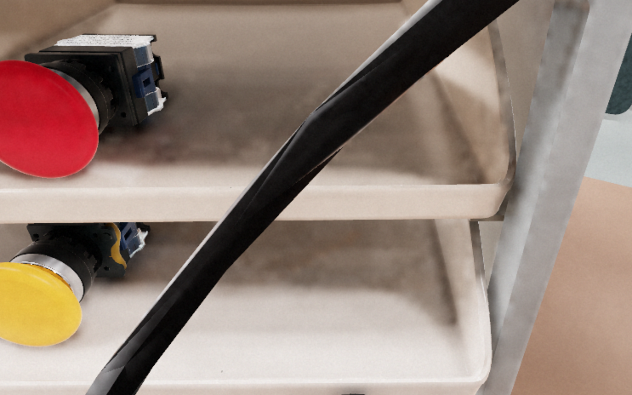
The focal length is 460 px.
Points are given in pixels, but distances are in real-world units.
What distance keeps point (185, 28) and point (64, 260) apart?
0.712ft

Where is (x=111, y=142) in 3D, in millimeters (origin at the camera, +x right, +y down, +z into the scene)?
(-81, -22, 192)

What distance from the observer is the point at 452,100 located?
7.87 inches

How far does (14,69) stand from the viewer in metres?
0.148

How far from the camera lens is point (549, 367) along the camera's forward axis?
0.334 m

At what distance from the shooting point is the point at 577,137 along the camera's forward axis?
0.370 feet

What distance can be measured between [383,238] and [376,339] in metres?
0.065

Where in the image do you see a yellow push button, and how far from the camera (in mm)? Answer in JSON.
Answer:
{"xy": [22, 314], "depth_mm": 176}

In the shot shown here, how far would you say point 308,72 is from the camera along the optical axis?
0.256 metres

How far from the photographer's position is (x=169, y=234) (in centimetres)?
24.8

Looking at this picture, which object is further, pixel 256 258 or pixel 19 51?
pixel 19 51

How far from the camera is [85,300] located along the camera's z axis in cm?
21.1

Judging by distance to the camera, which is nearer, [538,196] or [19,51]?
[538,196]

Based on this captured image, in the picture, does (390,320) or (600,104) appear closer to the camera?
(600,104)

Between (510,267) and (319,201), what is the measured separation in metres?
0.067

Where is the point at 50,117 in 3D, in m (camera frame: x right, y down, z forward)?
(-0.083, -0.025, 0.153)

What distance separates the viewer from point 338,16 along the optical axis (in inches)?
14.48

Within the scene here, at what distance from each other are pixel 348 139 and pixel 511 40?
5.74 inches

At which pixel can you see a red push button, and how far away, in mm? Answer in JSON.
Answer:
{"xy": [57, 125], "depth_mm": 154}
